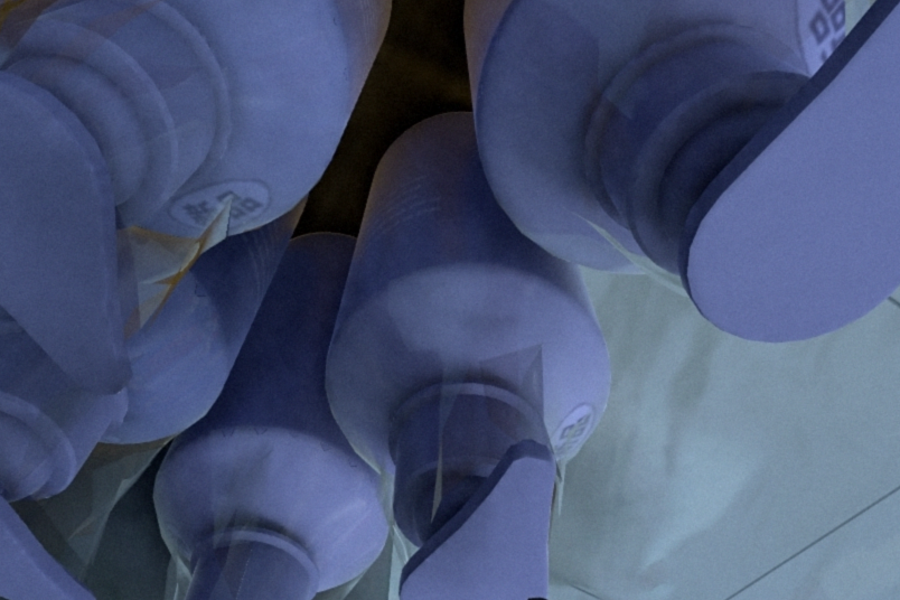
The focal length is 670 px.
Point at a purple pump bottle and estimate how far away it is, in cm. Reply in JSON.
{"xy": [490, 388], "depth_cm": 14.3}
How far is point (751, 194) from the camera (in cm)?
8.5
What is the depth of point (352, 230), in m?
0.329
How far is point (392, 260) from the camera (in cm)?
18.6
